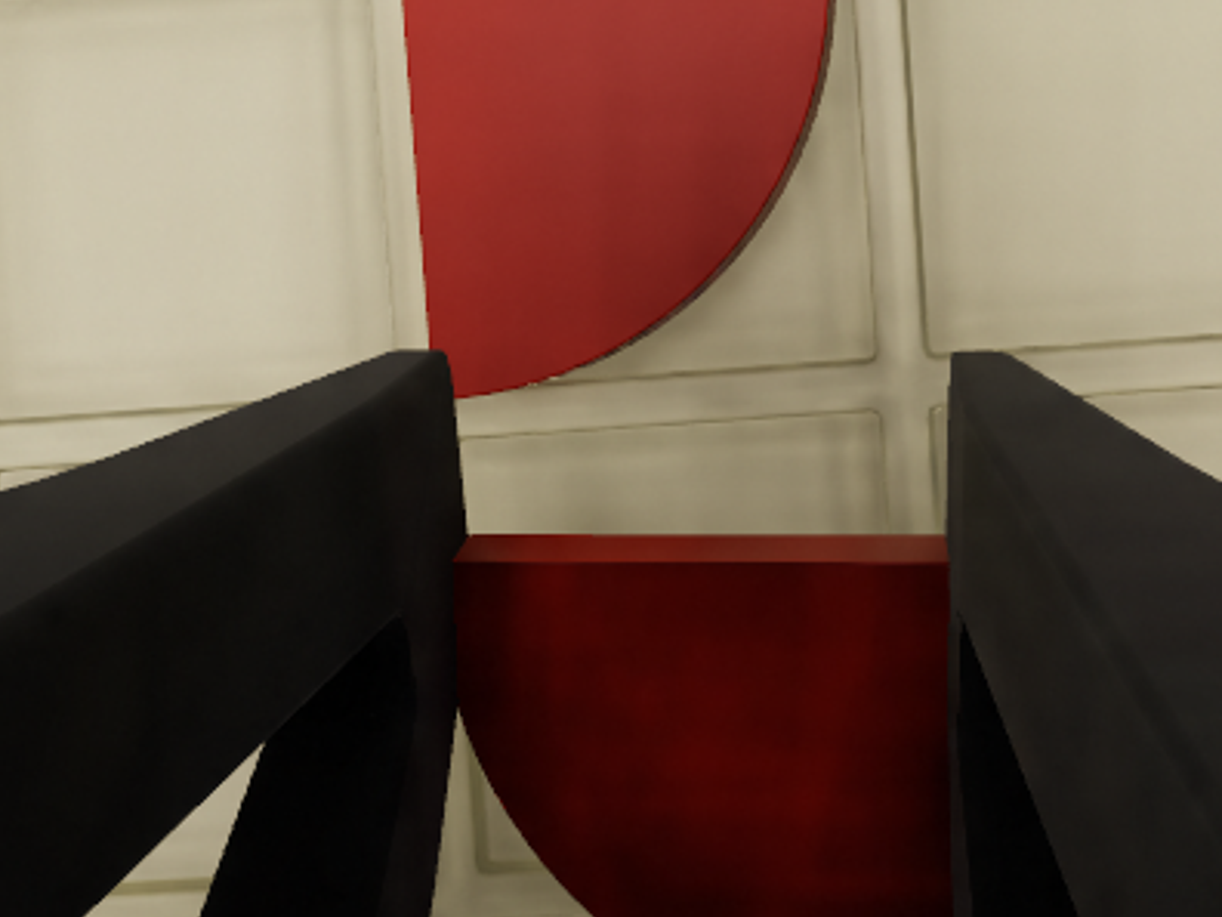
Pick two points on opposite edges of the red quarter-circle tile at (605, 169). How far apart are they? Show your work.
True span ≈ 2.3 cm
Opposite edges: (417, 185), (801, 153)
Span in the image = √((801 − 417)² + (185 − 153)²) = 385 px
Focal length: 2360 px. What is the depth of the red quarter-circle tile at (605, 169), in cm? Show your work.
Depth = focal length × true span ÷ span in the image = 2360 × 2.3 ÷ 385 = 14.1 cm
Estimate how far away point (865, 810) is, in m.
0.115
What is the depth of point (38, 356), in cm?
14.8
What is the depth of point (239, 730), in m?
0.079
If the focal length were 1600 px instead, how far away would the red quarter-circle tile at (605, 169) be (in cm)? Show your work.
Depth = focal length × true span ÷ span in the image = 1600 × 2.3 ÷ 385 = 9.6 cm
